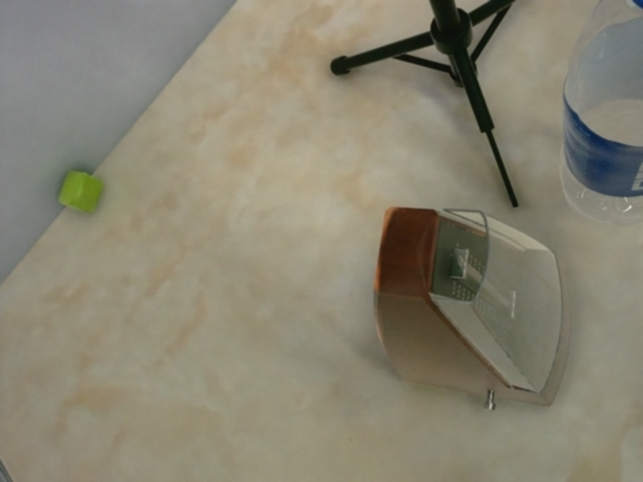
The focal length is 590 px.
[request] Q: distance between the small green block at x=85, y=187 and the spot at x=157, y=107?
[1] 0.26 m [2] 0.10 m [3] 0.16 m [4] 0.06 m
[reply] 2
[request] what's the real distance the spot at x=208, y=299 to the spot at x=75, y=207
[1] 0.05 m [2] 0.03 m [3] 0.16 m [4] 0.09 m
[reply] 3
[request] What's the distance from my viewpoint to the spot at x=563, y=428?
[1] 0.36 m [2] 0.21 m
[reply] 1
